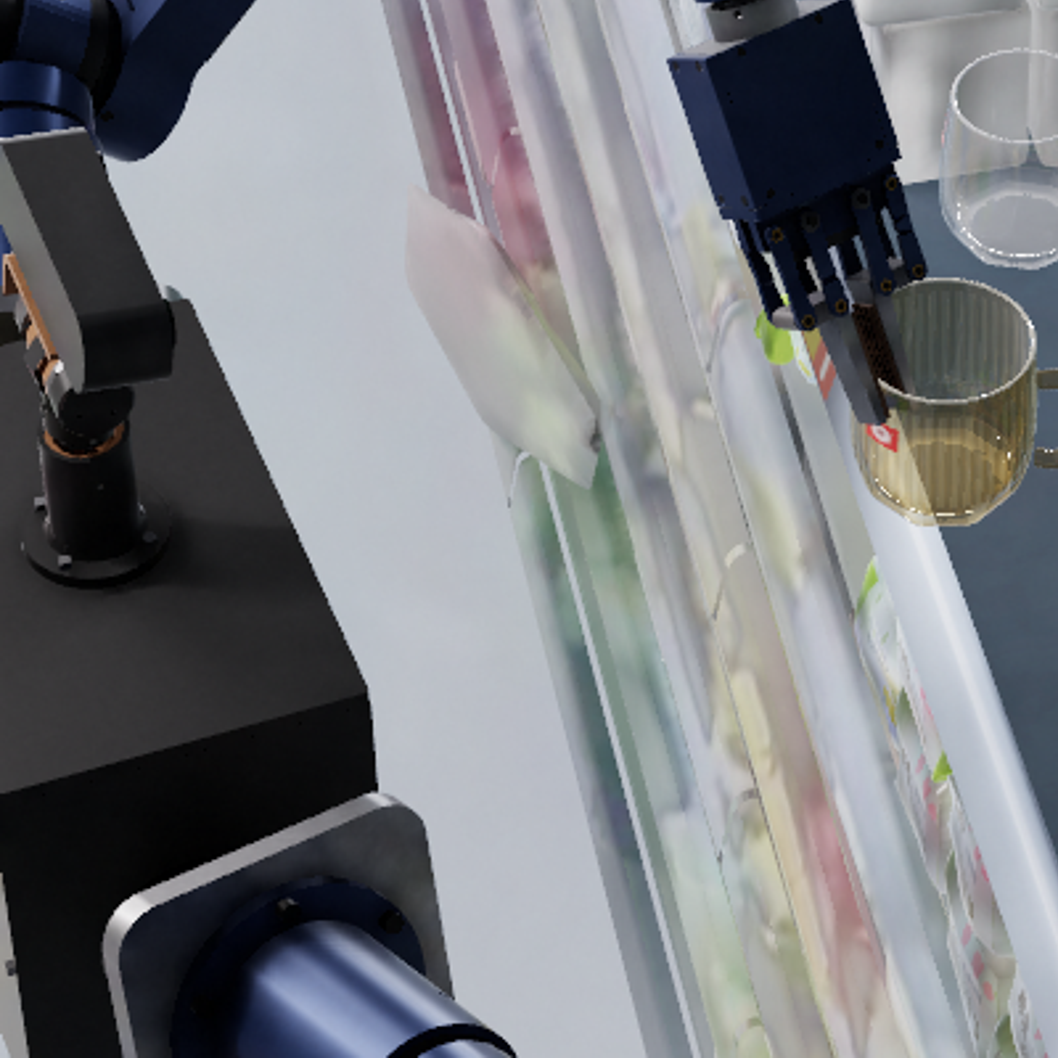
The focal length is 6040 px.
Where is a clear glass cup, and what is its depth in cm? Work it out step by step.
Location: (1019, 181)
Edges: (1022, 50), (1022, 267)
Size in pixels = 267 − 50 = 217 px
True size ≈ 11.2 cm
Depth = focal length × true size ÷ size in pixels = 6040 × 11.2 ÷ 217 = 311.7 cm
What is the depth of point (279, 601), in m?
2.83
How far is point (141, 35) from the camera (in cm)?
317.6
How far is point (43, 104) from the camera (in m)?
3.12
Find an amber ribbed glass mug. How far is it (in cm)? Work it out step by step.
Location: (942, 450)
Edges: (867, 486), (1033, 332)
Size in pixels = √((1033 − 867)² + (486 − 332)²) = 226 px
True size ≈ 10.9 cm
Depth = focal length × true size ÷ size in pixels = 6040 × 10.9 ÷ 226 = 291.3 cm
